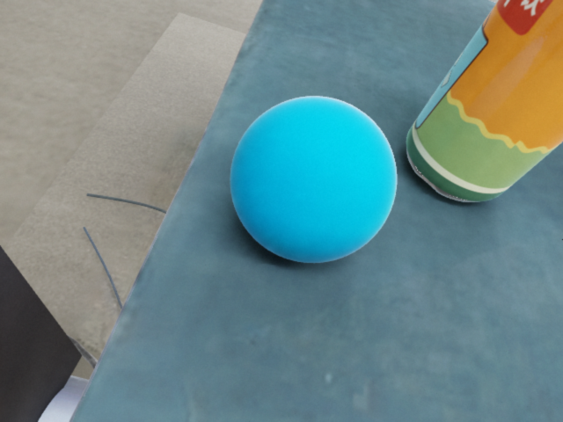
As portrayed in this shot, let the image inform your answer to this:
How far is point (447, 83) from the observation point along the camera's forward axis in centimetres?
17.7

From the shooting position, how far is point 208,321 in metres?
0.14

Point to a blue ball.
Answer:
(340, 185)

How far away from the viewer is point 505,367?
153mm

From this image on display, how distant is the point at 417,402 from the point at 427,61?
25.2cm

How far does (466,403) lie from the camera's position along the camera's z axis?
14.1 centimetres

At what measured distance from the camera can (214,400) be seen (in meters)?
0.12

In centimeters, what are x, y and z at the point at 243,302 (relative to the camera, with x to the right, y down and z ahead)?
(-1.5, 3.5, 14.3)

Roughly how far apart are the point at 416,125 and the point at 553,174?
0.380 feet

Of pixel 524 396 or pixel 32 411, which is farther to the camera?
pixel 32 411

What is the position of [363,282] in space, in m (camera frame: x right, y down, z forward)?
(0.036, 0.031, 0.161)

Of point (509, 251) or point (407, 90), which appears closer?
point (509, 251)

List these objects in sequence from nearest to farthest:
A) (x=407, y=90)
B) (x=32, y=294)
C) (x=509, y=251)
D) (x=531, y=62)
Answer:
(x=531, y=62) → (x=509, y=251) → (x=407, y=90) → (x=32, y=294)

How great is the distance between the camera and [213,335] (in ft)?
0.44

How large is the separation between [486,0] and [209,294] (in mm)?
449

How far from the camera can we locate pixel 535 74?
5.54 inches

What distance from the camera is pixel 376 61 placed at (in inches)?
10.71

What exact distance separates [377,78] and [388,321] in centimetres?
17.6
